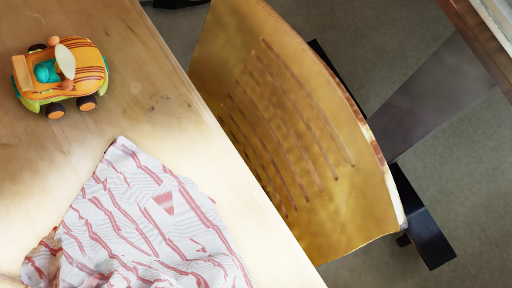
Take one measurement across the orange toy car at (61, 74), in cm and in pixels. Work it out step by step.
Actual span ≈ 12.3 cm
Opposite edges: (13, 87), (106, 64)
Span in pixels = √((106 − 13)² + (87 − 64)²) = 96 px
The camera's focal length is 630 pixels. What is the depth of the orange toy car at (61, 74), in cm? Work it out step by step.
Depth = focal length × actual span / span in pixels = 630 × 12.3 / 96 = 80.7 cm
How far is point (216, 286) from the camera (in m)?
0.697
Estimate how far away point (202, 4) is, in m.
1.669
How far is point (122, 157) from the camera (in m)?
0.787
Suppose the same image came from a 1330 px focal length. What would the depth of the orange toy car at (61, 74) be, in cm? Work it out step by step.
Depth = focal length × actual span / span in pixels = 1330 × 12.3 / 96 = 170.4 cm
